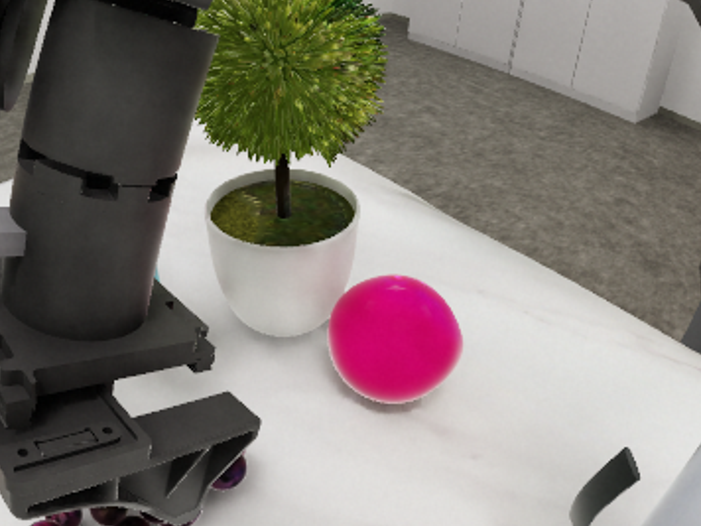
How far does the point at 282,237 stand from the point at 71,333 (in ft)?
0.57

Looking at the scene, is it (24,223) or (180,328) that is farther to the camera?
(180,328)

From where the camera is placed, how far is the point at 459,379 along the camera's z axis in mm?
352

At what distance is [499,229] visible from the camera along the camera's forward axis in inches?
73.94

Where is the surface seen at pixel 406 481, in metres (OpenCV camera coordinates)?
(0.027, 0.116, 0.289)

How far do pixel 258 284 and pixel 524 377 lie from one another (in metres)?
0.18

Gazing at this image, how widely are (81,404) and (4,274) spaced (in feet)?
0.16

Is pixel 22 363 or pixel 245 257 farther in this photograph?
pixel 245 257

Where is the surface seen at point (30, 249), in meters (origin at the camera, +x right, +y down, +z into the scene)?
(-0.101, -0.003, 0.162)

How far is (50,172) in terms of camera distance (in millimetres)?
154

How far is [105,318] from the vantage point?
177 mm

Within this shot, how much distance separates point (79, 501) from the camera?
6.18 inches

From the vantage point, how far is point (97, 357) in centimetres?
17.1

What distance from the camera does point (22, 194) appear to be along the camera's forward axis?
159mm

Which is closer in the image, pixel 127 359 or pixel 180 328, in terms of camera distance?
pixel 127 359

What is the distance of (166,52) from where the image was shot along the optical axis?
15.0cm

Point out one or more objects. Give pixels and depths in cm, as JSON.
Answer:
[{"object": "potted green plant", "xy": [316, 30], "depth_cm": 25.7}, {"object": "pink round toy", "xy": [373, 343], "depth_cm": 29.3}]

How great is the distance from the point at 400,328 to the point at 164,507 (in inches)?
5.71
